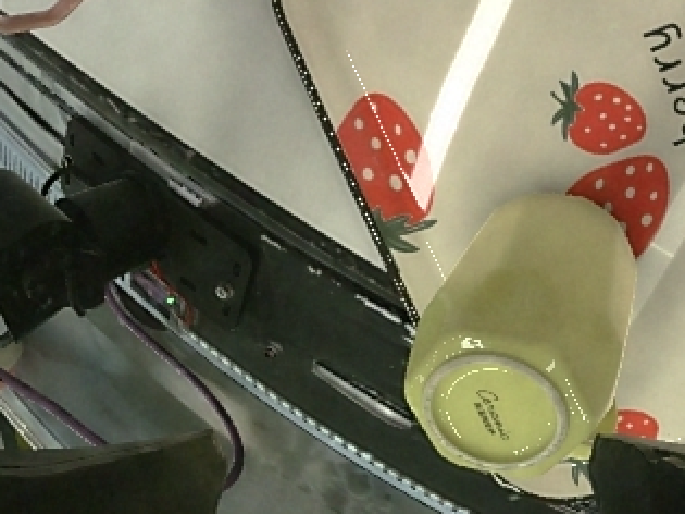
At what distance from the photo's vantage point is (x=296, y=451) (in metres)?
0.405

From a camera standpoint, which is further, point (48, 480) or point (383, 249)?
point (383, 249)

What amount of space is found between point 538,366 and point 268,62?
0.222 metres

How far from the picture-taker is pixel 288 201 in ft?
1.061

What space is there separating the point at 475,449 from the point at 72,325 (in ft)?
1.491

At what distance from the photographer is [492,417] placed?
172 millimetres

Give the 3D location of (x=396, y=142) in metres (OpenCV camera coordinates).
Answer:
(0.027, -0.057, 0.272)

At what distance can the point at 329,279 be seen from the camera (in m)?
0.327

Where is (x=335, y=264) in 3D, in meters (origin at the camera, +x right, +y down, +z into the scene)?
(-0.004, 0.005, 0.335)

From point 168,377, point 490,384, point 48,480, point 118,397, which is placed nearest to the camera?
point 48,480

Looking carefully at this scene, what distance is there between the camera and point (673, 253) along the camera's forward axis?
0.225 metres

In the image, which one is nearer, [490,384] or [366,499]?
[490,384]

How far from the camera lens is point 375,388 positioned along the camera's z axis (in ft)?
1.122

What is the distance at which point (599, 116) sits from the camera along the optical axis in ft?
0.720

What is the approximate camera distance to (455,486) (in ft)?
1.127

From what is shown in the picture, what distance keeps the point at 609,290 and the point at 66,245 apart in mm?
265

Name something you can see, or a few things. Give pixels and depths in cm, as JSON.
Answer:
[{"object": "strawberry tray", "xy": [488, 27], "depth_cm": 22.8}, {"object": "yellow green mug", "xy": [542, 299], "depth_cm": 16.6}]

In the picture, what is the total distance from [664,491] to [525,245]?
0.127 meters
